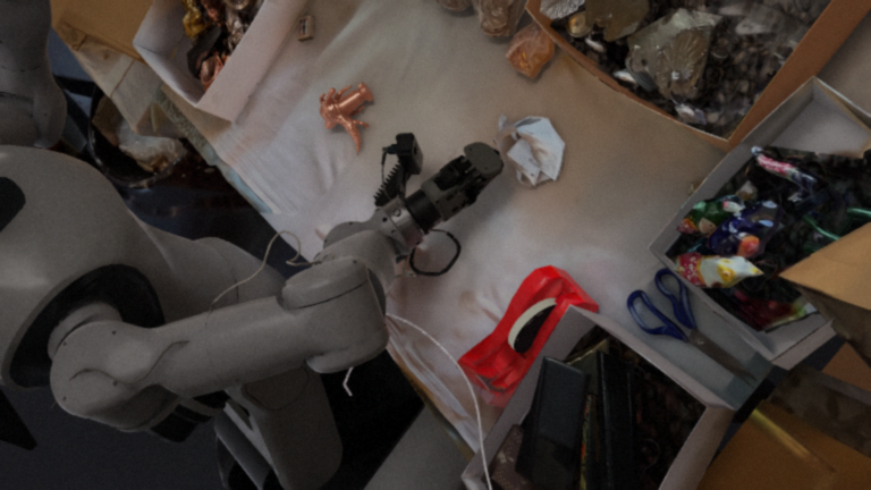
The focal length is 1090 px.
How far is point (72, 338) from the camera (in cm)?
128.2
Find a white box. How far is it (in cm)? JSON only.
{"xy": [581, 320], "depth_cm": 145.2}
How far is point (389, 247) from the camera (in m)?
1.506
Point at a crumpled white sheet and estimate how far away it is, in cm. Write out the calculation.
Position in the image: (540, 137)
Endpoints: (508, 159), (554, 130)
Size in the image = √((554 − 508)² + (159 − 130)²) = 54 px
True size ≈ 7.9 cm
Depth = focal length × true size ÷ size in the image = 1090 × 7.9 ÷ 54 = 159.5 cm
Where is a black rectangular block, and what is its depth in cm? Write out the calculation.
Position in the image: (546, 463)
Endpoints: (527, 418), (581, 432)
Size in the image = √((581 − 527)² + (432 − 418)²) = 56 px
True size ≈ 7.5 cm
Depth = focal length × true size ÷ size in the image = 1090 × 7.5 ÷ 56 = 146.0 cm
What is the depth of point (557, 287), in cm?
150.2
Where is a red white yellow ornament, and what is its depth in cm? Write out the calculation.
Position in the image: (694, 263)
Endpoints: (673, 267), (755, 275)
Size in the image = √((755 − 673)² + (275 − 267)²) = 82 px
True size ≈ 10.3 cm
Depth = focal length × true size ÷ size in the image = 1090 × 10.3 ÷ 82 = 136.9 cm
